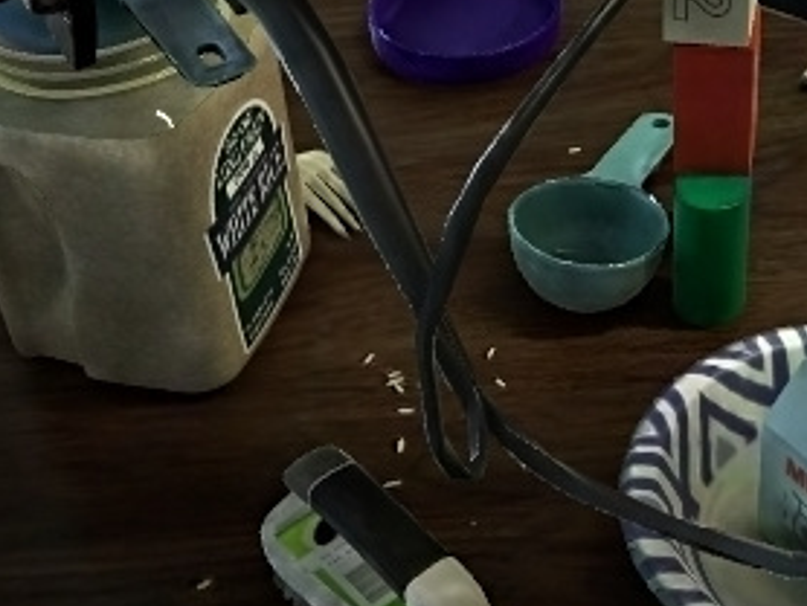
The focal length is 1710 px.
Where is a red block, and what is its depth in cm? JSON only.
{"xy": [706, 94], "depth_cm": 62.5}
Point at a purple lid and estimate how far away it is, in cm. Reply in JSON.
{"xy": [500, 33], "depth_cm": 82.9}
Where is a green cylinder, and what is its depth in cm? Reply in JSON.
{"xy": [701, 276], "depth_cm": 65.5}
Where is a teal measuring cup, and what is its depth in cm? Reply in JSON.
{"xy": [593, 233], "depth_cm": 70.4}
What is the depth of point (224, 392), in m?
0.653
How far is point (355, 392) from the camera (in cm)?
65.1
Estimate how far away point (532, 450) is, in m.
0.293
